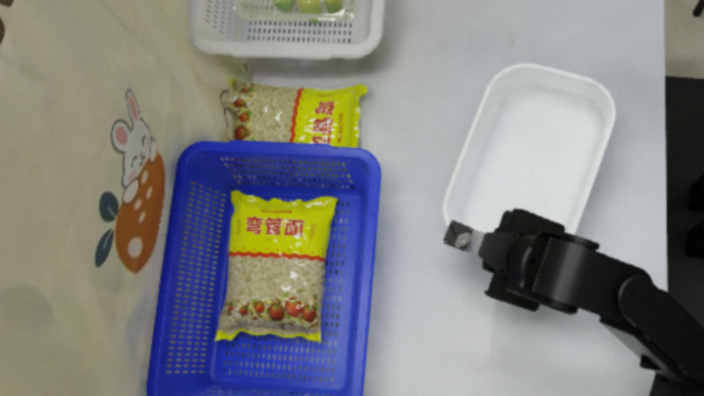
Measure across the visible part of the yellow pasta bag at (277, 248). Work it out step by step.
Physical span ≈ 18.1 cm
Edge pixels: (268, 333), (283, 202)
Apparent span = sqrt((283 - 268)^2 + (333 - 202)^2) = 132 px
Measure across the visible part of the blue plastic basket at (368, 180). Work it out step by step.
Physical span ≈ 27.1 cm
Edge pixels: (160, 275), (371, 293)
Apparent span = sqrt((371 - 160)^2 + (293 - 275)^2) = 212 px
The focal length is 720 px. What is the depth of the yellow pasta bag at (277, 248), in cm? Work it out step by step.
Distance = focal length * physical span / apparent span = 720 * 18.1 / 132 = 98.7 cm
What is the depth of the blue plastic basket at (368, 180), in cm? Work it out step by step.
Distance = focal length * physical span / apparent span = 720 * 27.1 / 212 = 92.0 cm
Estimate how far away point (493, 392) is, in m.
0.938
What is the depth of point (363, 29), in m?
1.051
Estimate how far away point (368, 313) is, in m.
0.871
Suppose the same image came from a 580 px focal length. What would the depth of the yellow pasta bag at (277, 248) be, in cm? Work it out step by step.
Distance = focal length * physical span / apparent span = 580 * 18.1 / 132 = 79.5 cm
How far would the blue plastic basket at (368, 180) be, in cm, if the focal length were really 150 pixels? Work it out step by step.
Distance = focal length * physical span / apparent span = 150 * 27.1 / 212 = 19.2 cm
